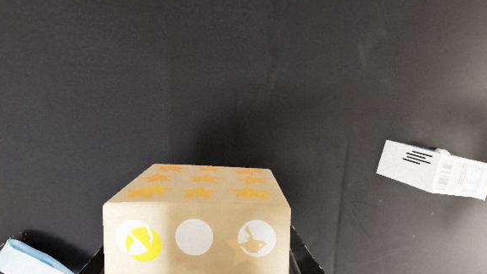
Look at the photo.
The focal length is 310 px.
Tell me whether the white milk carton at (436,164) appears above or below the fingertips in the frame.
above
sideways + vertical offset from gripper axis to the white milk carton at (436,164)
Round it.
22 cm to the right; 7 cm down
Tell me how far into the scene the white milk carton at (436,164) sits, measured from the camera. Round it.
31 cm
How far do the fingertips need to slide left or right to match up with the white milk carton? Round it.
22 cm to the right
